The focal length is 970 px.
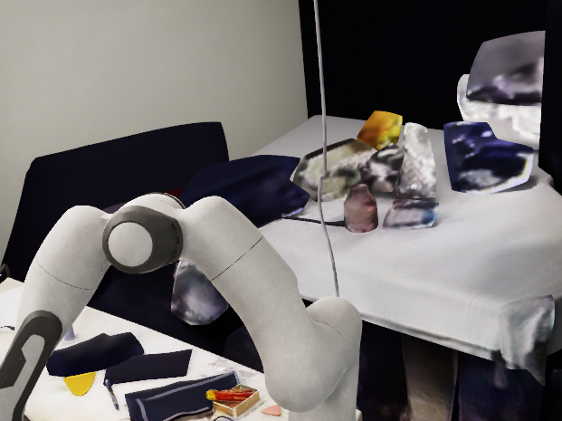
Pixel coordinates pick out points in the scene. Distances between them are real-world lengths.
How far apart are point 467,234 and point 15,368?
1.613 metres

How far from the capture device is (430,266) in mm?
2620

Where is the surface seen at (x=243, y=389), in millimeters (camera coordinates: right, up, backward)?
(-79, -384, -2077)

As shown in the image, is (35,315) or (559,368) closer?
(35,315)

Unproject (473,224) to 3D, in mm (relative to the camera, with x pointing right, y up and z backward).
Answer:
(569, -40, -2863)

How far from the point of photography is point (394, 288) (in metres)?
2.574

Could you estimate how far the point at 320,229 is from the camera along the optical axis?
2.947 m

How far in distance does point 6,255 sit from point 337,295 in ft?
5.756

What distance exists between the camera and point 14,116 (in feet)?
10.864

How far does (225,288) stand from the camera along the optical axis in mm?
1492

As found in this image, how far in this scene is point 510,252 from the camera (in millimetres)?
2651

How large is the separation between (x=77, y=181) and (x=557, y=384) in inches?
68.77

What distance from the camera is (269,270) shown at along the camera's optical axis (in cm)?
148.3

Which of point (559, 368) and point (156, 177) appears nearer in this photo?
point (559, 368)

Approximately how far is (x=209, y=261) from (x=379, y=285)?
46.93 inches

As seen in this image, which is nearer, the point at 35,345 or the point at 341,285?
the point at 35,345

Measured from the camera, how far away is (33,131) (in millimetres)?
3379
